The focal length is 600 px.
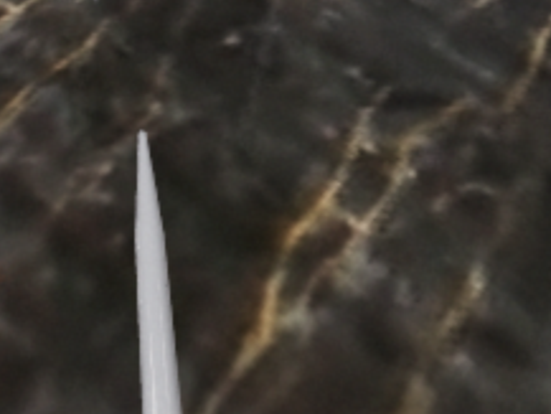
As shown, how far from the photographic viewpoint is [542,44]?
24.9 cm

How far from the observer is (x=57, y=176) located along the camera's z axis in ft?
0.593

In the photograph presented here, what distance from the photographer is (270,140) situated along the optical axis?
0.203 metres

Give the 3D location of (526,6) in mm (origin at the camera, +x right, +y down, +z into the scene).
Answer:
(96, -80, 260)

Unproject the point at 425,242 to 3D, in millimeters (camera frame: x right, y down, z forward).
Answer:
(42, 10, 195)

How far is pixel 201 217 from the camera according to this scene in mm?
184

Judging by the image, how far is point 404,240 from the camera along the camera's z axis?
19.4cm

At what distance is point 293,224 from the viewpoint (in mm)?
189

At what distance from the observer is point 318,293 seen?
18.0cm

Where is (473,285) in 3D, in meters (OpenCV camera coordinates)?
(0.054, 0.022, 0.191)

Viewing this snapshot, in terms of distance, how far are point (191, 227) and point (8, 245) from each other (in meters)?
0.054

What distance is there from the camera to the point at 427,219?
20.0 centimetres

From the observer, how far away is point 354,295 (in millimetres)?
182
